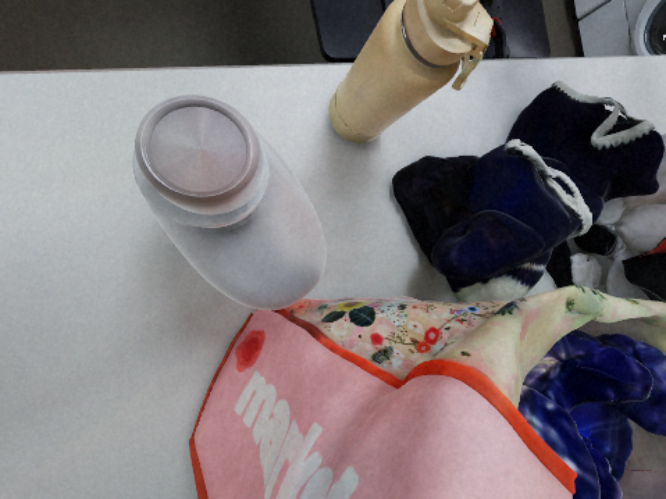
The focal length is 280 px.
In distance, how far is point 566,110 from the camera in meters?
0.428

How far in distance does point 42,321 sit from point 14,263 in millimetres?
70

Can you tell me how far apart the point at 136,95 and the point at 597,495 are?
0.566m

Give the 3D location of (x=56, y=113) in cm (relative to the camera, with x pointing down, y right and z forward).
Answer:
(-16.3, -31.1, 34.3)

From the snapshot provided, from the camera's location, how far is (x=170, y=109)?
10.5 cm

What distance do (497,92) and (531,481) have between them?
61.1cm

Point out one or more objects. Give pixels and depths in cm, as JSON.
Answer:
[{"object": "beige water bottle", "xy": [377, 100], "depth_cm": 29.3}, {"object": "black cloth", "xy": [426, 216], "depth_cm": 43.9}, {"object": "navy garment", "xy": [516, 211], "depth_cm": 37.5}]

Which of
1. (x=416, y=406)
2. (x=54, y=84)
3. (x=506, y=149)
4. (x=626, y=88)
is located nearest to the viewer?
(x=416, y=406)

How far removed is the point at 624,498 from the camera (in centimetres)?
31.1

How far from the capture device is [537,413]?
0.211 metres

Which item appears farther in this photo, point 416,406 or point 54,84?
point 54,84

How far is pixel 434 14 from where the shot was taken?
193 millimetres

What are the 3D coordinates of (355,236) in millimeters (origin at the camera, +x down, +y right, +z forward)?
(-27, 43, 446)

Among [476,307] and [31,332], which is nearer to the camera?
[476,307]

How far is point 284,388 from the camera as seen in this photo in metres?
0.316

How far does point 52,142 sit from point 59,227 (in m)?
0.097

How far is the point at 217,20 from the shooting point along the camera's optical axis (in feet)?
3.887

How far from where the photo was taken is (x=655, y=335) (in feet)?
0.897
